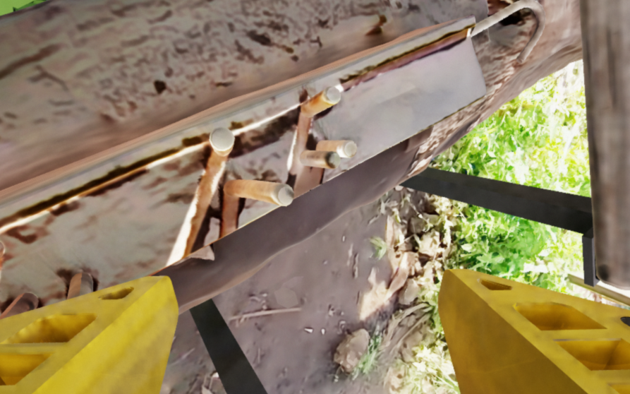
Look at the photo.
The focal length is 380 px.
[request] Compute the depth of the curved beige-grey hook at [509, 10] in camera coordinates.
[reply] 34.2cm
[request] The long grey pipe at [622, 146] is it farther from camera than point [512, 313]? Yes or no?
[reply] yes
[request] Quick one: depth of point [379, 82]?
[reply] 23.6cm
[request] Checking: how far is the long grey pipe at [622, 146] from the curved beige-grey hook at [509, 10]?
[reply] 19.4cm
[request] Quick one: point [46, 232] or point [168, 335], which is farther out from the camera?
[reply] point [46, 232]
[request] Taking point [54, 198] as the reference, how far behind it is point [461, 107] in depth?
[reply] 10.7cm
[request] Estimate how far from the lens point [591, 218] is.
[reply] 56.9cm
